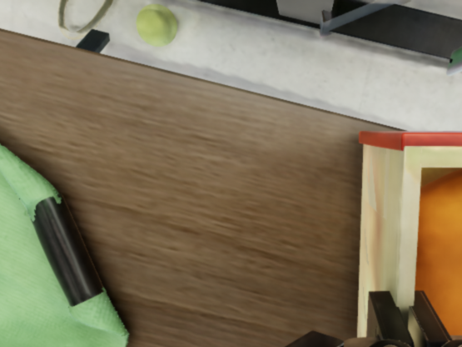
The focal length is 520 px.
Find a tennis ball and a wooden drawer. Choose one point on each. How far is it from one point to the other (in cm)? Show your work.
Tennis ball: at (159, 23), depth ≈ 82.5 cm
Wooden drawer: at (380, 233), depth ≈ 18.4 cm
Gap in the image plane ≈ 42.2 cm
Depth gap = 82.5 − 18.4 = 64.1 cm
Total distance = √(gap in the image plane² + depth gap²) = √(42.2² + 64.1²) = 76.7 cm
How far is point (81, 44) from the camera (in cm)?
83.4
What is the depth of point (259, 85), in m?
0.905
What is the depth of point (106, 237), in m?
0.249
